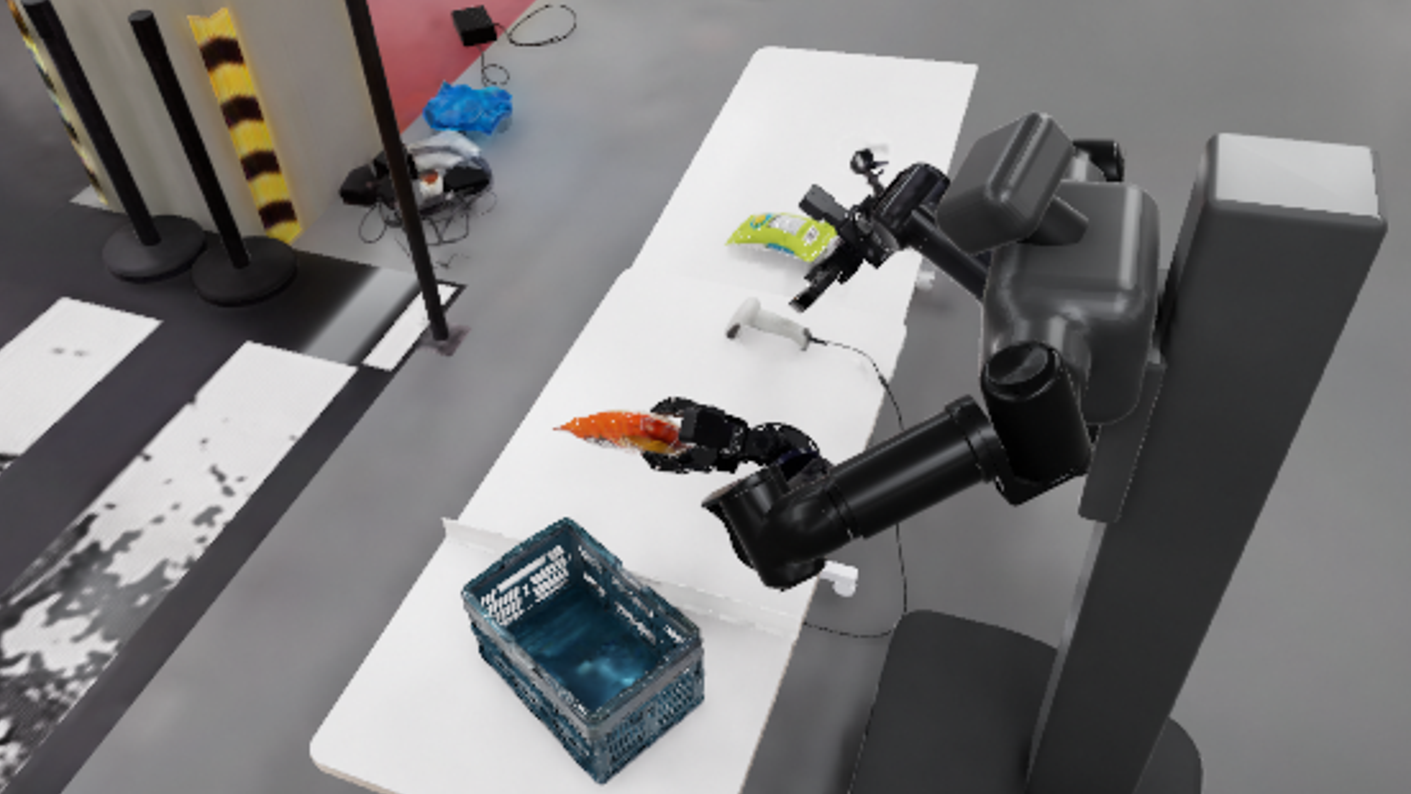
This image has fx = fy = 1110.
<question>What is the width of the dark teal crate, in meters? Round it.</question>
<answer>~0.3 meters.</answer>
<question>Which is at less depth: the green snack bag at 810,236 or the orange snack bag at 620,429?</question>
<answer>The orange snack bag.</answer>
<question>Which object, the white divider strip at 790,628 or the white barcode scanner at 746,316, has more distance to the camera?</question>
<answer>The white barcode scanner.</answer>
